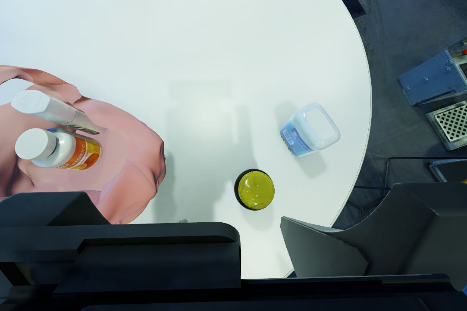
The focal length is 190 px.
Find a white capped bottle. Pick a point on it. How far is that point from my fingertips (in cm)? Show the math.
Where the fingertips would meet: at (234, 222), depth ≈ 14.9 cm
White capped bottle: at (72, 150), depth ≈ 26.2 cm
Forward = object depth − fingertip depth = 26.2 − 14.9 = 11.3 cm
Right of the fingertips ≈ -22.1 cm
Down from the fingertips ≈ -4.2 cm
Straight-line distance = √(forward² + right² + down²) = √(11.3² + (-22.1)² + (-4.2)²) = 25.2 cm
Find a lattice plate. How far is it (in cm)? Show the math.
Position in the image: (451, 131)
Opposite edges: (455, 108), (465, 136)
Size in pixels = √((465 − 455)² + (136 − 108)²) = 30 px
Actual size ≈ 20.9 cm
Depth = focal length × actual size ÷ size in pixels = 190 × 20.9 ÷ 30 = 132.4 cm
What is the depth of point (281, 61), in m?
0.378
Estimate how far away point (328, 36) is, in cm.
39.4
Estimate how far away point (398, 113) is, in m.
1.447
